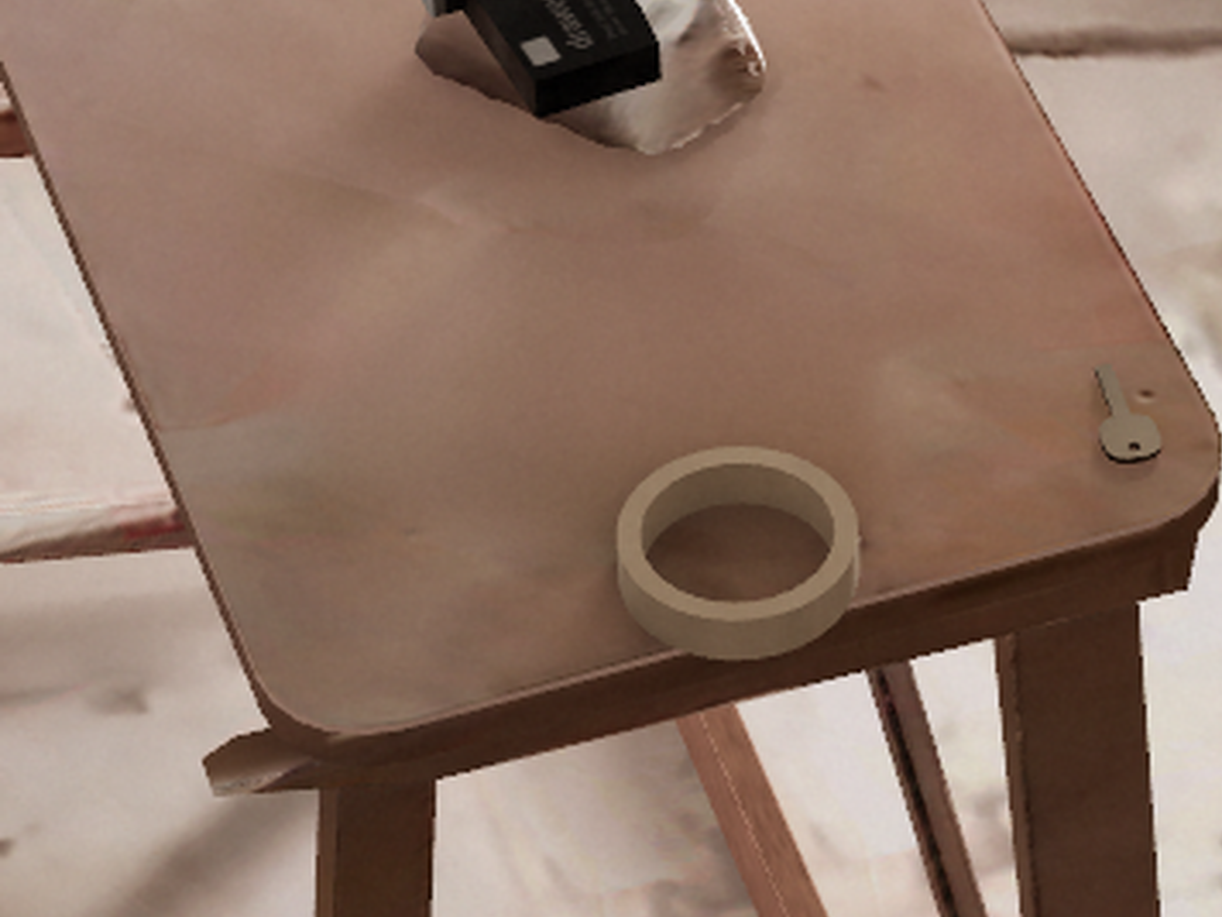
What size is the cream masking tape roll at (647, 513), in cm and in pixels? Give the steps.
Physical size ≈ 9.1 cm
Edge pixels: (617, 552), (857, 552)
Apparent size = 857 − 617 = 240 px
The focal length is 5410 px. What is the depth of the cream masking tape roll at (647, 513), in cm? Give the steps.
Distance = focal length × physical size / apparent size = 5410 × 9.1 / 240 = 205.1 cm
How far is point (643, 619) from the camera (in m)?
2.045
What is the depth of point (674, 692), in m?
2.101
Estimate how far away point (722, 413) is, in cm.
213.7
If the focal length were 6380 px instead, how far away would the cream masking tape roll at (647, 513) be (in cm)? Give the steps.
Distance = focal length × physical size / apparent size = 6380 × 9.1 / 240 = 241.9 cm
